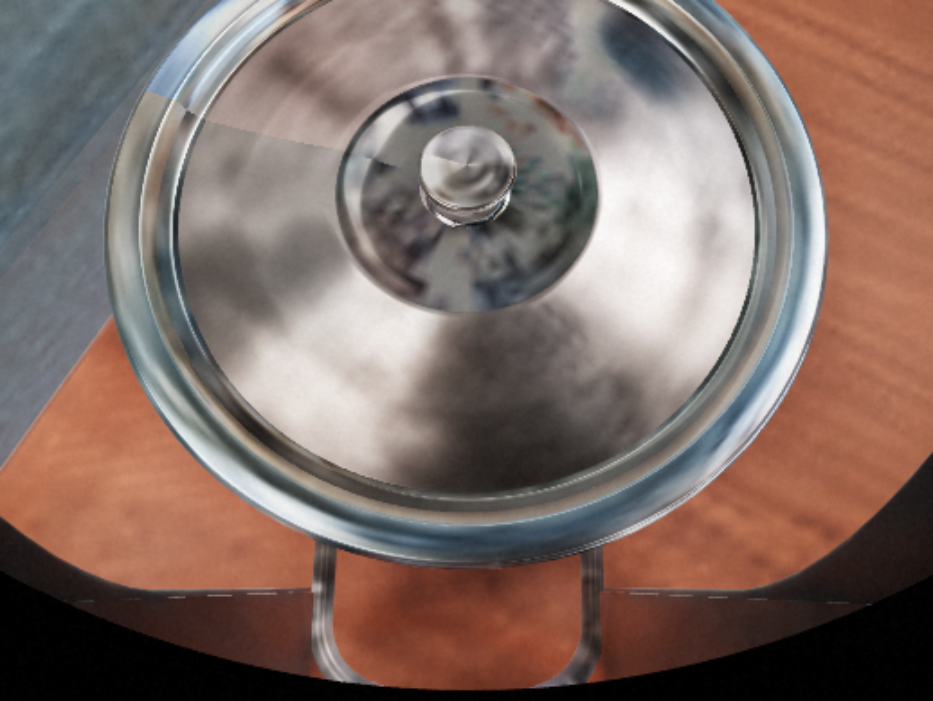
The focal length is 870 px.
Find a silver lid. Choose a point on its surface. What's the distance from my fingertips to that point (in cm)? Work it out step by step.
Where the fingertips would meet: at (449, 620), depth ≈ 11.8 cm
Silver lid: at (602, 319), depth ≈ 11.5 cm
Forward = object depth - fingertip depth = 11.5 - 11.8 = -0.3 cm
Right of the fingertips ≈ 2.0 cm
Down from the fingertips ≈ -4.1 cm
Distance = sqrt(forward^2 + right^2 + down^2) = sqrt((-0.3)^2 + 2.0^2 + (-4.1)^2) = 4.6 cm
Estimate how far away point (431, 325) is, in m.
0.11
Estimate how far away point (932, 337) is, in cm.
14.8
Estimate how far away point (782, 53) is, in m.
0.17
